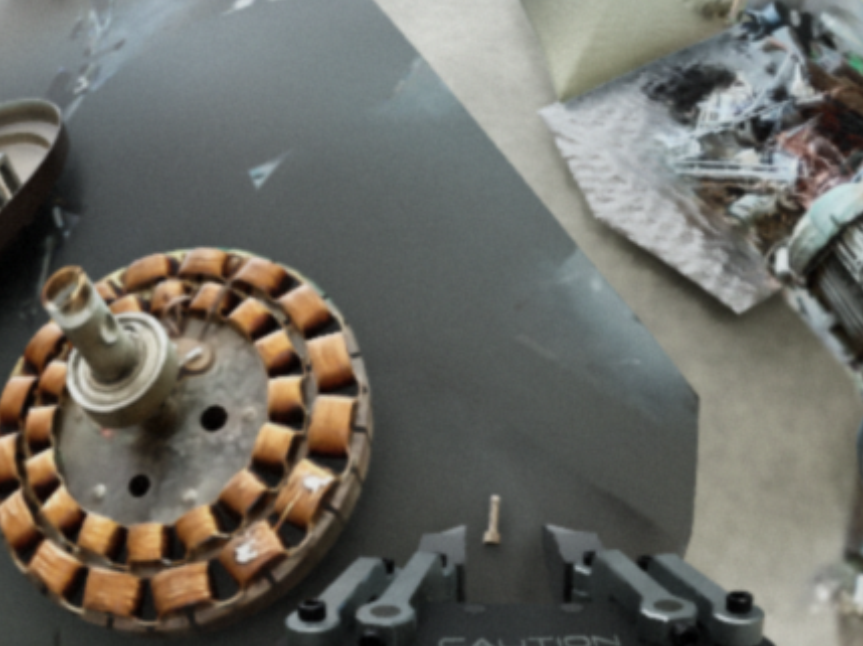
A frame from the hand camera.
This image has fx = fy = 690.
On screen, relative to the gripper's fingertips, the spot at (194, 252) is higher.
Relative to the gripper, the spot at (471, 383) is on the left.
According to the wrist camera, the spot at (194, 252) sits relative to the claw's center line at 10 cm up.
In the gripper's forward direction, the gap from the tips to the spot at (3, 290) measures 7 cm.
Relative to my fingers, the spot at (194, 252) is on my left.
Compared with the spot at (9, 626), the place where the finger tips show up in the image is higher.
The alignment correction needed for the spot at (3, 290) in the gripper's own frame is 26 cm left and 9 cm up.
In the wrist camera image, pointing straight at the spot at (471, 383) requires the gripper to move up.
